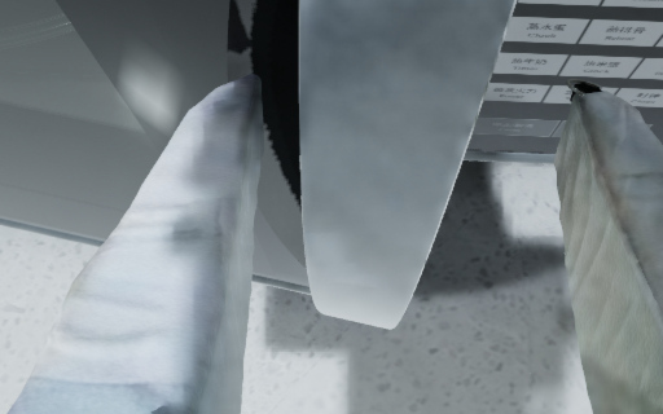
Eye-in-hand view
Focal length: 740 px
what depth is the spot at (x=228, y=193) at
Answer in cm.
about 9.0 cm
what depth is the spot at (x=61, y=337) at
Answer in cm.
about 7.1 cm
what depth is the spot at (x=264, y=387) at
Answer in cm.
about 31.4 cm
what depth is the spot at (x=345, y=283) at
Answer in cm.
about 14.3 cm
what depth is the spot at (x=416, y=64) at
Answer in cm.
about 7.8 cm
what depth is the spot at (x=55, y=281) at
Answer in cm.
about 32.9 cm
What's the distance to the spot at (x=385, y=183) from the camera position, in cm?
about 10.0 cm
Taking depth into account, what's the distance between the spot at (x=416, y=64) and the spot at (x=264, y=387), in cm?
about 25.6 cm
